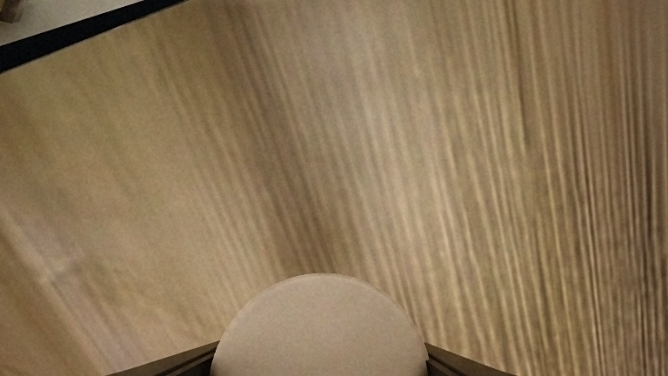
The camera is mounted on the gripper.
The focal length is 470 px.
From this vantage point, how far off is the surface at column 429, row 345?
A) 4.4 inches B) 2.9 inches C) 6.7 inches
B
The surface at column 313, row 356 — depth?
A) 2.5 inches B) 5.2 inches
A
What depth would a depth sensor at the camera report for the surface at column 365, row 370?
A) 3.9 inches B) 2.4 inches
B
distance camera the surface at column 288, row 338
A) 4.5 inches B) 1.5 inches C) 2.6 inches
C
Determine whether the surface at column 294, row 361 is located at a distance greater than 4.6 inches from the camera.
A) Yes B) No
B
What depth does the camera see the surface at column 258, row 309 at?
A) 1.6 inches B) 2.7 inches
B
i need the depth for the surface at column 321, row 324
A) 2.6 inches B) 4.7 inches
A
